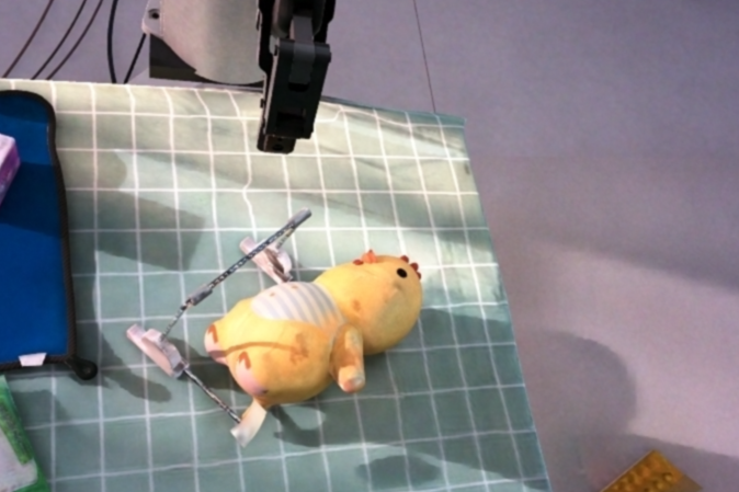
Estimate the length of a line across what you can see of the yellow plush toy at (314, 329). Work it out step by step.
True size ~ 11.0 cm
Endpoints: (291, 281), (345, 391)
Size in pixels = sqrt((345 - 291)**2 + (391 - 281)**2) = 123 px
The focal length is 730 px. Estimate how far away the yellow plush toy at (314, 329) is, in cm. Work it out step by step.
Depth = focal length * true size / size in pixels = 730 * 11.0 / 123 = 65.3 cm
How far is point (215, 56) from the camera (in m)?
0.785
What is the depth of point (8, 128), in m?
0.723
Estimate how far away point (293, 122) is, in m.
0.382
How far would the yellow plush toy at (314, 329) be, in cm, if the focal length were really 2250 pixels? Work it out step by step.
Depth = focal length * true size / size in pixels = 2250 * 11.0 / 123 = 201.2 cm
